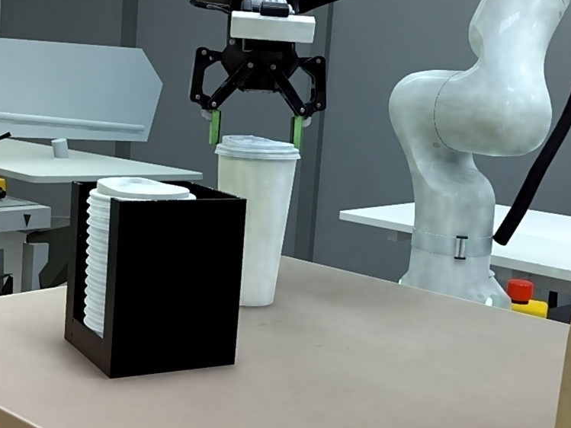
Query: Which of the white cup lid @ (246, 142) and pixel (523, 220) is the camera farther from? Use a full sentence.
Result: Seen from the camera, of the white cup lid @ (246, 142) and pixel (523, 220) the further one is pixel (523, 220).
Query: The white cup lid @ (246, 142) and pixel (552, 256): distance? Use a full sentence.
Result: Taking depth into account, the white cup lid @ (246, 142) and pixel (552, 256) are 89.7 centimetres apart.
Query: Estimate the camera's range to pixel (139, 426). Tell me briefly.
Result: Pixel (139, 426) is at a depth of 60.3 centimetres.
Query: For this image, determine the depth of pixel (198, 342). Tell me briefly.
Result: The image puts pixel (198, 342) at a depth of 72.2 centimetres.
